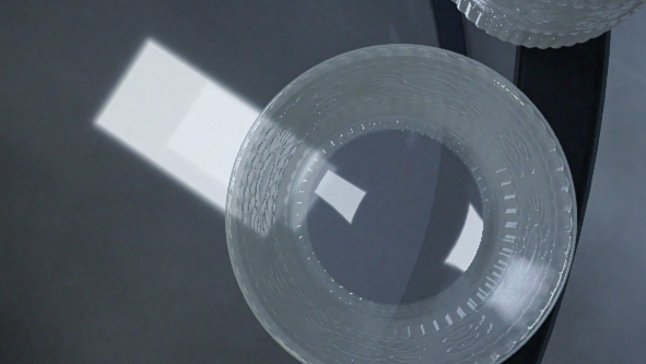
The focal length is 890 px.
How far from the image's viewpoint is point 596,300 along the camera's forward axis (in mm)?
714

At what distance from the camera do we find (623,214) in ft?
2.35

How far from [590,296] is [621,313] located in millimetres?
27

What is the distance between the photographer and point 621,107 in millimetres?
718

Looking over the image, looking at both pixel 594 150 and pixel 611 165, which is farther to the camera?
pixel 611 165

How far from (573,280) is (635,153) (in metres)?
0.11

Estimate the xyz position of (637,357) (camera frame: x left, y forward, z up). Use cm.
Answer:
(-25.0, 71.0, -14.0)

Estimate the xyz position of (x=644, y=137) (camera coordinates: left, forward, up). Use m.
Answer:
(-0.257, 0.716, 0.036)

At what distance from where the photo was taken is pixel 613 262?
714 mm

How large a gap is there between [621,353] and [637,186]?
0.13 m

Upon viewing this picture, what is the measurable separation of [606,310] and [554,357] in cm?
5.5

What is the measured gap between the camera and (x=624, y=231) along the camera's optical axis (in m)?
0.71

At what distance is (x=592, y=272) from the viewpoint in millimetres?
715

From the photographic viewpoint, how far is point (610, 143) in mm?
718

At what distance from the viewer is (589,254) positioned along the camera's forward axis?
2.347 ft

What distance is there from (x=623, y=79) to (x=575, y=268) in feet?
0.51

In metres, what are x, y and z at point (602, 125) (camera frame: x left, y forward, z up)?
(-0.224, 0.719, 0.046)

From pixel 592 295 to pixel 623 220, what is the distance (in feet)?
0.21

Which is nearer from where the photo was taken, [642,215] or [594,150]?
[594,150]

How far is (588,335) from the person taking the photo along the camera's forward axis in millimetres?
713
